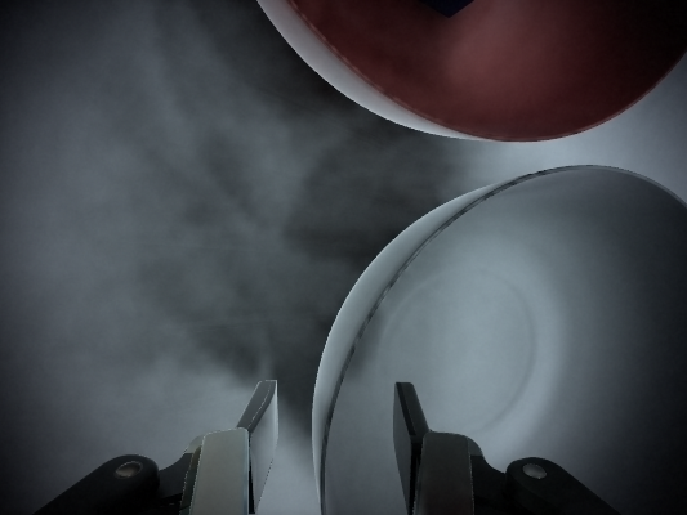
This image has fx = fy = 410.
What's the distance from my viewpoint to the spot at (627, 252)?
Options: 17 centimetres | 36 centimetres | 75 centimetres
17 centimetres
What's the 3D distance the spot at (150, 326) to the spot at (320, 291)?
Options: 10 centimetres | 7 centimetres
7 centimetres
How far is the spot at (360, 385) from where the picture was taken?
Options: 32 centimetres | 18 centimetres | 10 centimetres
18 centimetres
Any idea how far the spot at (360, 385) is from the spot at (500, 119)?
Options: 7 centimetres | 12 centimetres
12 centimetres
How far is the spot at (26, 222) from the spot at (177, 178)?
Options: 2 centimetres | 5 centimetres
5 centimetres
Is the spot at (177, 178) more distant from the camera than 20 centimetres?
Options: Yes | No
No
Depth check: which is nearer the camera, the spot at (500, 119) or the spot at (320, 291)?
Options: the spot at (320, 291) | the spot at (500, 119)
the spot at (500, 119)
How far off is the spot at (26, 222) from whoever took this picture?
Options: 7 centimetres | 27 centimetres | 53 centimetres | 14 centimetres
14 centimetres
